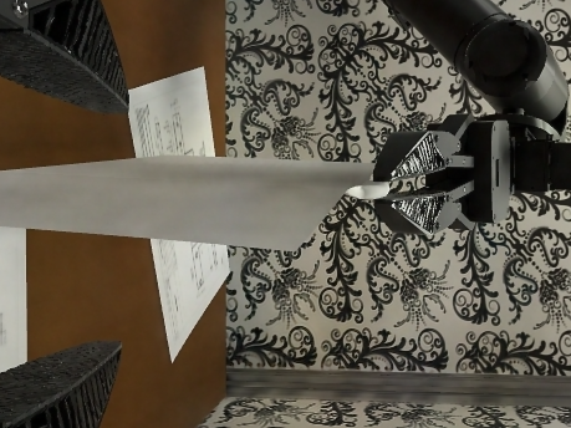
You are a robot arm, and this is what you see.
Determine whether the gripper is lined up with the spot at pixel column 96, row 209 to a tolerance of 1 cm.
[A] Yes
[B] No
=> [B]
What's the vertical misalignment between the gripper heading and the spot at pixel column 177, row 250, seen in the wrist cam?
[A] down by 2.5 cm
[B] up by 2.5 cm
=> [A]
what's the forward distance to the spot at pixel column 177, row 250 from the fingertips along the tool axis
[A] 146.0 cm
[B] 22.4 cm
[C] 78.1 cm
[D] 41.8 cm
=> [D]
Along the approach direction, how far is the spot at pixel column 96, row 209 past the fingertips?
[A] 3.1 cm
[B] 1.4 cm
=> [A]
